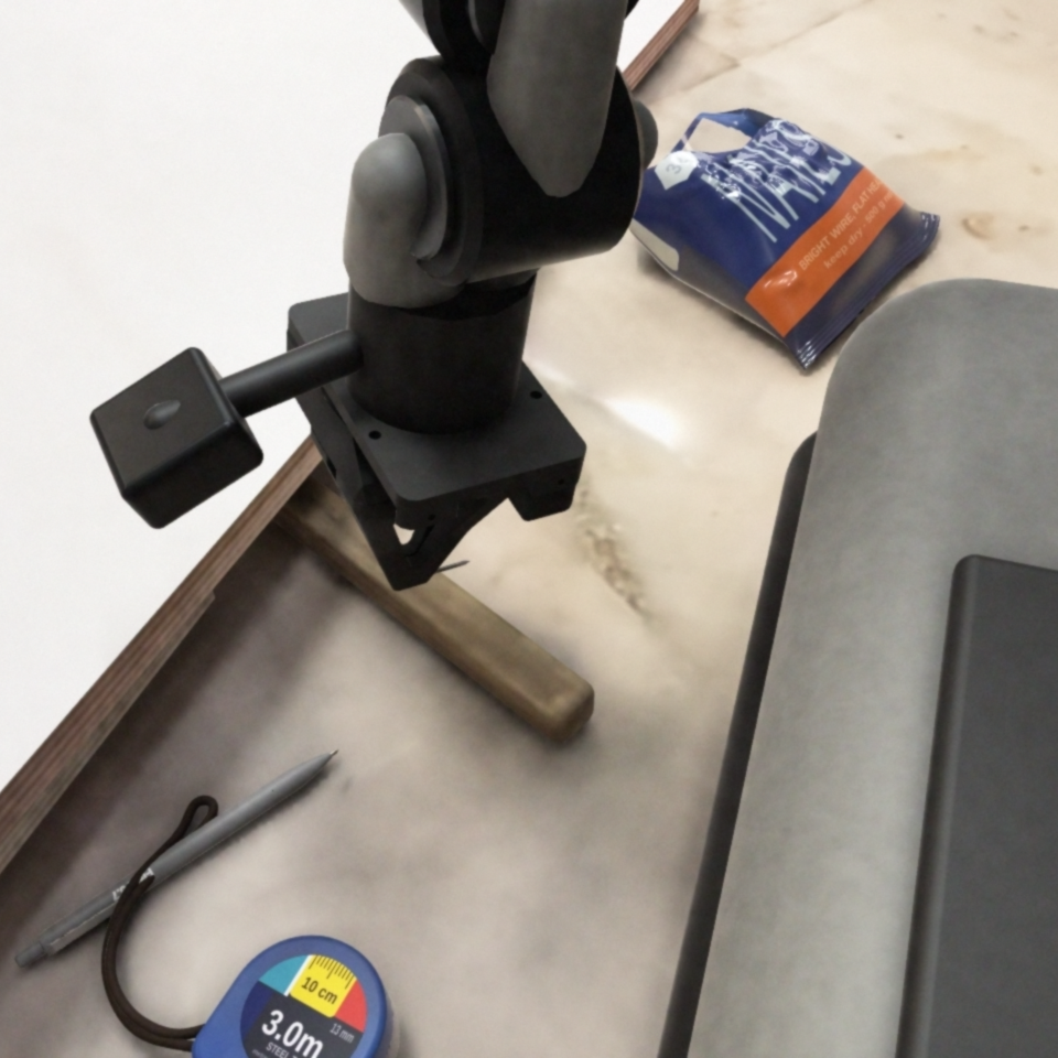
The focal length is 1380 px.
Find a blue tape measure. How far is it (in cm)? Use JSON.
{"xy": [294, 1002], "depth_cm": 46.8}
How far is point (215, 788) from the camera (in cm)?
56.1
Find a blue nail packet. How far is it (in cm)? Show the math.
Position in the image: (819, 251)
Edges: (672, 149), (876, 296)
Size in the image = √((876 − 672)² + (296 − 149)²) = 251 px
Physical size ≈ 12.6 cm
Depth = focal length × physical size / size in the image = 1380 × 12.6 / 251 = 69.3 cm
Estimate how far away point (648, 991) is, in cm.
49.2
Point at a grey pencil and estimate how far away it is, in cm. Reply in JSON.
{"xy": [227, 828], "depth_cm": 54.1}
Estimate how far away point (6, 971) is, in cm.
52.0
